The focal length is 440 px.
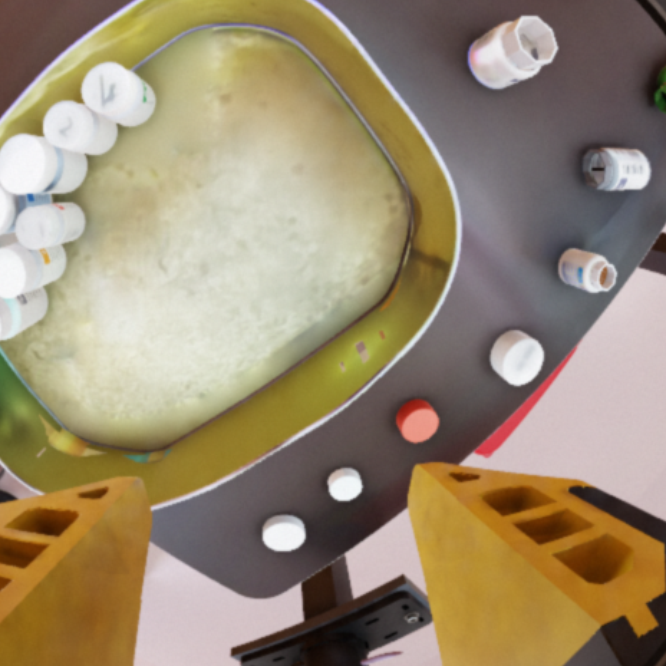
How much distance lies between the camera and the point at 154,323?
0.842 ft

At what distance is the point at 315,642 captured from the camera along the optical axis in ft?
1.16

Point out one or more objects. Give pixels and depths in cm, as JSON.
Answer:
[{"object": "standing bottle", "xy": [115, 92], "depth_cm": 16.9}, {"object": "white bottle", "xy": [526, 55], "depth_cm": 18.6}]

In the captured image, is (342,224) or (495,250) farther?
(495,250)

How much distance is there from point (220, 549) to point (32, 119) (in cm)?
34.2

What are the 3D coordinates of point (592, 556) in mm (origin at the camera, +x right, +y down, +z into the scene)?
(41, 35, 54)

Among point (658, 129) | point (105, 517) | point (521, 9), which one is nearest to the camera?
point (105, 517)

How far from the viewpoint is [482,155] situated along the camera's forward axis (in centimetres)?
25.6

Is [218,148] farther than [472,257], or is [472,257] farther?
[472,257]

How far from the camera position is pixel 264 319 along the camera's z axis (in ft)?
0.87

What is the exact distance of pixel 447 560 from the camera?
0.07m

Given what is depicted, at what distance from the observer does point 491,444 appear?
0.73 meters

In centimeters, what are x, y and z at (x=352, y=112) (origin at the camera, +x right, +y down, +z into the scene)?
(1.5, -12.8, 23.3)

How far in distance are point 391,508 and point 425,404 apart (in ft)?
0.33

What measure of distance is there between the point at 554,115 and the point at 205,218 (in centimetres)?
24.9

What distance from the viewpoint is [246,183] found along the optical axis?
0.781 ft

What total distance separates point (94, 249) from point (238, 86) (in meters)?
0.13

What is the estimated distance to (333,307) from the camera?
269 millimetres
